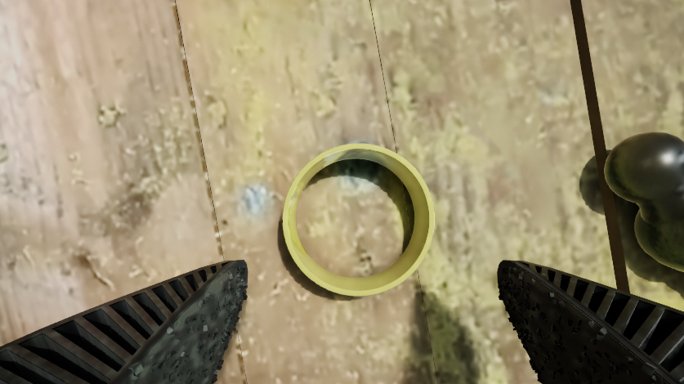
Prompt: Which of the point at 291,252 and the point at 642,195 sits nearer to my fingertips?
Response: point at 291,252

